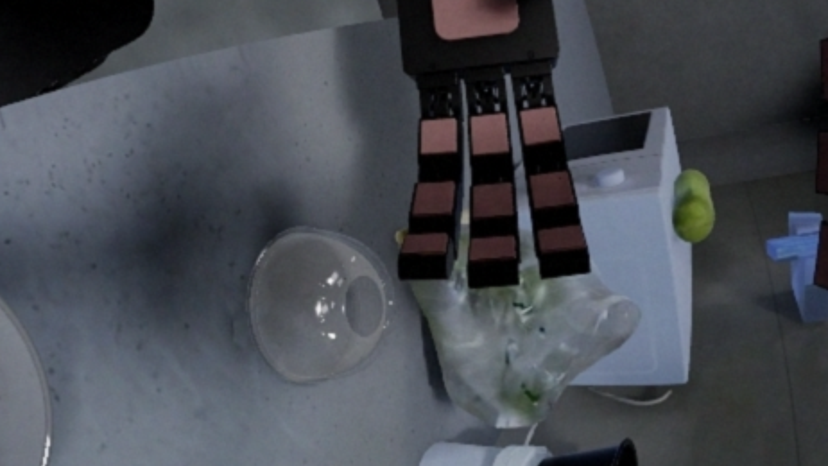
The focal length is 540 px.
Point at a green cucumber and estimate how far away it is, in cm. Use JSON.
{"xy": [687, 214], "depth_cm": 60.5}
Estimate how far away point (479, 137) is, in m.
0.35
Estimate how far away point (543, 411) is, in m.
0.45
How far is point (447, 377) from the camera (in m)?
0.51
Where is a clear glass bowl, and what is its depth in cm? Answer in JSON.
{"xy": [314, 327], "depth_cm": 36.0}
